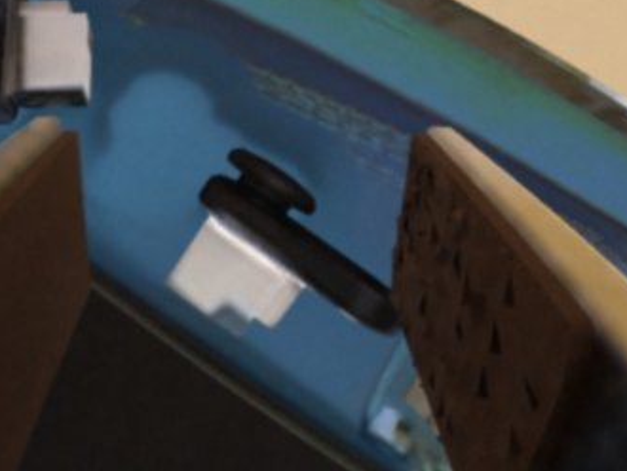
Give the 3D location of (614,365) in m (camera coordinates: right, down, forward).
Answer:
(0.020, 0.008, 0.038)

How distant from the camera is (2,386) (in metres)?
0.051

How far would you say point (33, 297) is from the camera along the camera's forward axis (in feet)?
0.198

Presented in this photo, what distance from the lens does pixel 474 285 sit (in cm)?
5.9

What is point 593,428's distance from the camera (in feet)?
0.129

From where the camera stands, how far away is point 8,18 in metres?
0.127

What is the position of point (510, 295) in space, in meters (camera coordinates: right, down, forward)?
(0.016, 0.005, 0.050)

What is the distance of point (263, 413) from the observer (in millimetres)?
135

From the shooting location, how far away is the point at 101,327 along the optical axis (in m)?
0.134

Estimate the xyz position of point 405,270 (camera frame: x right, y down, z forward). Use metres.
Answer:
(0.012, 0.005, 0.083)

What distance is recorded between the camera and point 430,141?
79 mm

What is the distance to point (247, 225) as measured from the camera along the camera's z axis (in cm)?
12.3
